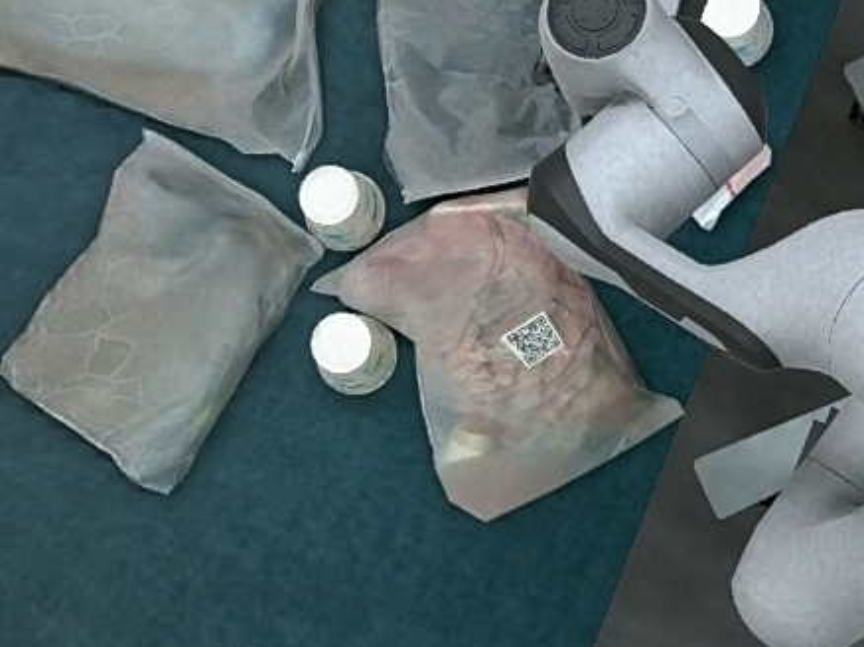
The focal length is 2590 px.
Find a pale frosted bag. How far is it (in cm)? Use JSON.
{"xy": [210, 2], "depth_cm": 231.2}
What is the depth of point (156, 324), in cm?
228.7
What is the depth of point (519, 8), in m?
2.273
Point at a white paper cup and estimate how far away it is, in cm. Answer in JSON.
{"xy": [328, 200], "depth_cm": 225.2}
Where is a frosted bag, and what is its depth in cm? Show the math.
Location: (448, 277)
Opposite edges: (414, 220), (580, 475)
Span in the image = √((580 − 414)² + (475 − 220)²) = 304 px
Actual span ≈ 26.7 cm
Distance from the camera = focal length × actual span ÷ span in the image = 2590 × 26.7 ÷ 304 = 227.5 cm
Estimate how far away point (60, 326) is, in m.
2.314
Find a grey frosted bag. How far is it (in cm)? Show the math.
Location: (190, 253)
Opposite edges: (80, 434), (239, 181)
Span in the image = √((239 − 80)² + (434 − 181)²) = 299 px
Actual span ≈ 26.6 cm
Distance from the camera = focal length × actual span ÷ span in the image = 2590 × 26.6 ÷ 299 = 230.4 cm
